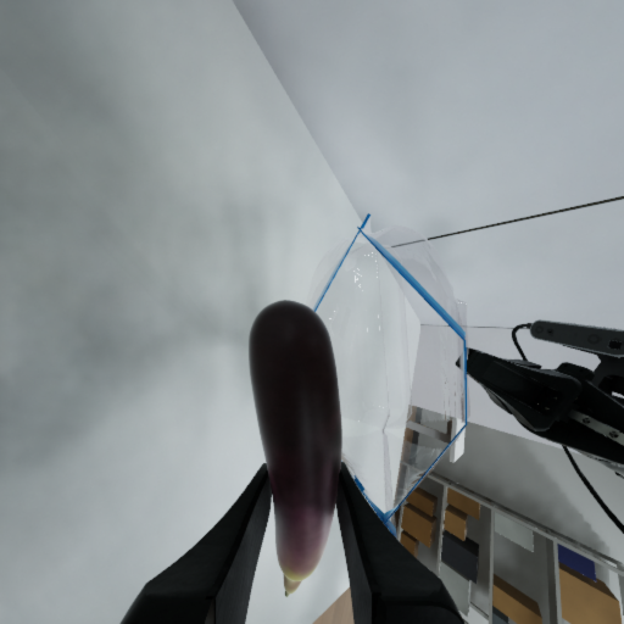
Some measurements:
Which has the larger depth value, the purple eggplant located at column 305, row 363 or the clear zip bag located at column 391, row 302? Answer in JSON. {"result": "clear zip bag"}
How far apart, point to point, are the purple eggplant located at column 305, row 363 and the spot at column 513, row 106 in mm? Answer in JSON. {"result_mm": 318}
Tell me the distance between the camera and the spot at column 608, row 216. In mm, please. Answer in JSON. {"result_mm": 248}
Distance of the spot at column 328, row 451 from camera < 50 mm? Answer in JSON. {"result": false}
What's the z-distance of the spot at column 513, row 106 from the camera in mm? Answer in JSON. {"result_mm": 196}
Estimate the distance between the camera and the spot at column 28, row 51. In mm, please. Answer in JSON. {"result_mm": 105}
